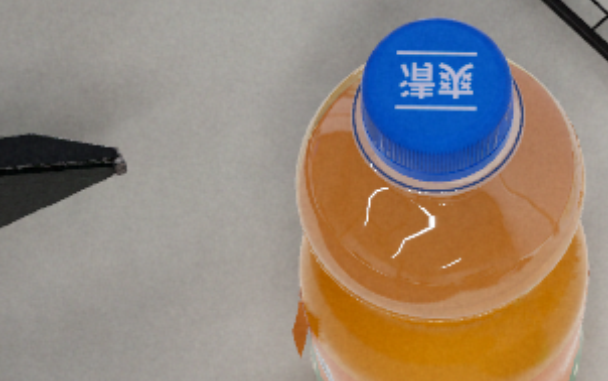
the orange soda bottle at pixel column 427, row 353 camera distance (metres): 0.69
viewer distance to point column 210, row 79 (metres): 0.81
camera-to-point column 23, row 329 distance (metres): 0.79
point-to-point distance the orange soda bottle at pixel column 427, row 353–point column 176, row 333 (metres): 0.11
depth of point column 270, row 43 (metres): 0.82
